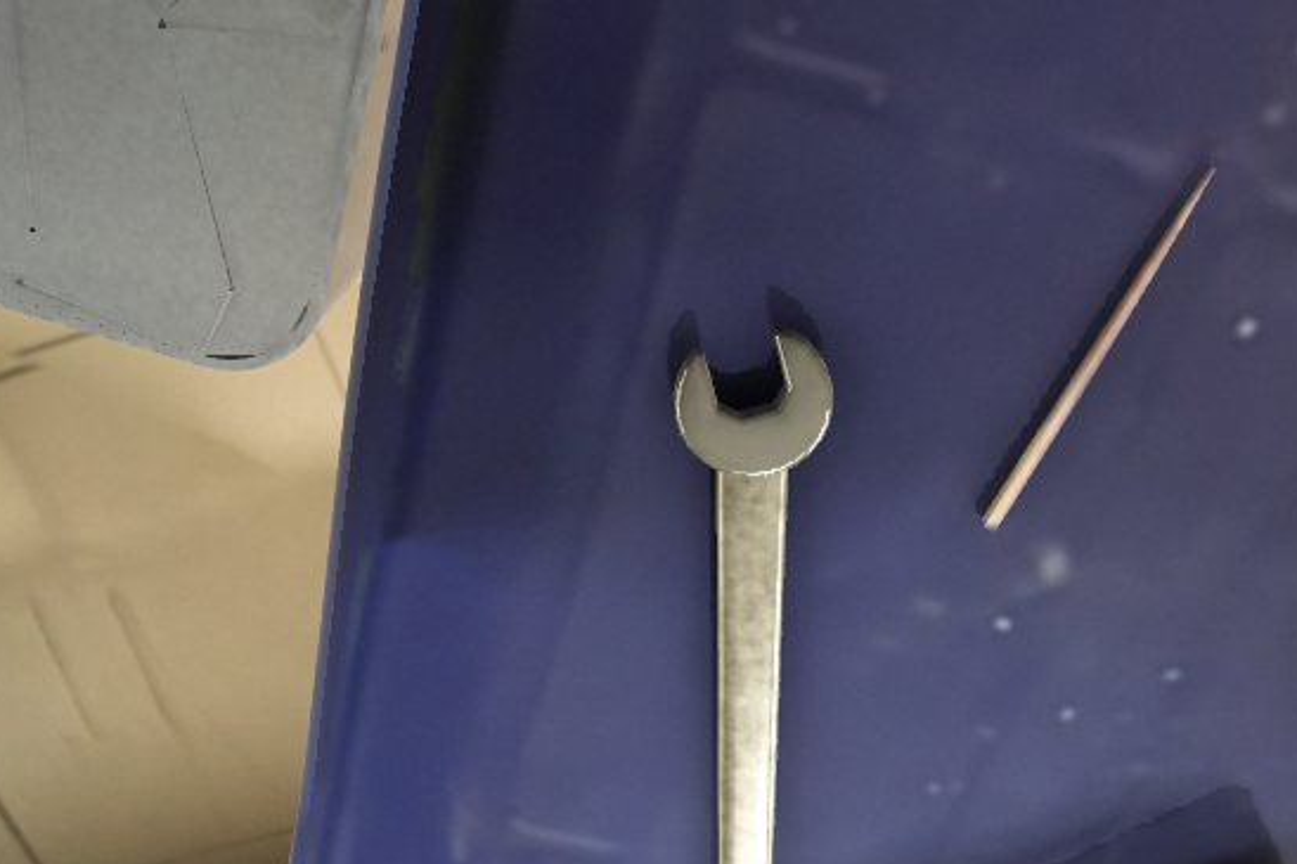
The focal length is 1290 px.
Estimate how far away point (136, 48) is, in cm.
54.9
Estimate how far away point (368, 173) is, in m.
0.615
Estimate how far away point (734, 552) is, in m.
0.191
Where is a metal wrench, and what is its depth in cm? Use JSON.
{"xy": [756, 458], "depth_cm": 18.4}
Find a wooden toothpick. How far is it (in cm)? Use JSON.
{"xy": [1082, 375], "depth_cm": 18.1}
